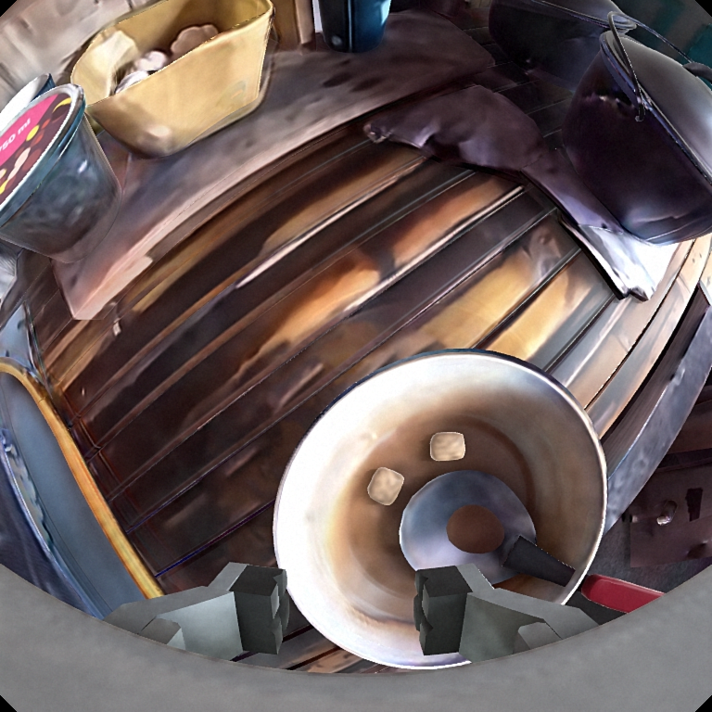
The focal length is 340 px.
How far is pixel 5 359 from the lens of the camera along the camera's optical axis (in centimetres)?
20.0

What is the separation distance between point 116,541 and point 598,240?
1.465ft

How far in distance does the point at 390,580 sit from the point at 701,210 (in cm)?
35.6

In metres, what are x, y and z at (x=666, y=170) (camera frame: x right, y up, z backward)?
(0.226, 0.135, -0.145)

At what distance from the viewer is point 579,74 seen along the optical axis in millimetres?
237

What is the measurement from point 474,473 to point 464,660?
0.402 ft

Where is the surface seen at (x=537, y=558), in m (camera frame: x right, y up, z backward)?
(0.114, -0.127, -0.165)

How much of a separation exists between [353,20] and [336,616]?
1.471 feet

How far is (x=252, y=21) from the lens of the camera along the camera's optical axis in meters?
0.128

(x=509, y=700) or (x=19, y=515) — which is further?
(x=19, y=515)

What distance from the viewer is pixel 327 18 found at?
0.197m

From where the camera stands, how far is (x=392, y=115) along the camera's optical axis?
0.250 meters

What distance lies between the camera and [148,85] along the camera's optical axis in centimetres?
12.8

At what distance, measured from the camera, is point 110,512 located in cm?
18.3

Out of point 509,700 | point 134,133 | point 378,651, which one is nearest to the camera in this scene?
point 509,700

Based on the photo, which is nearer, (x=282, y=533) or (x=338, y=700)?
(x=338, y=700)

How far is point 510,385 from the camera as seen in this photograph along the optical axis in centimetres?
17.9
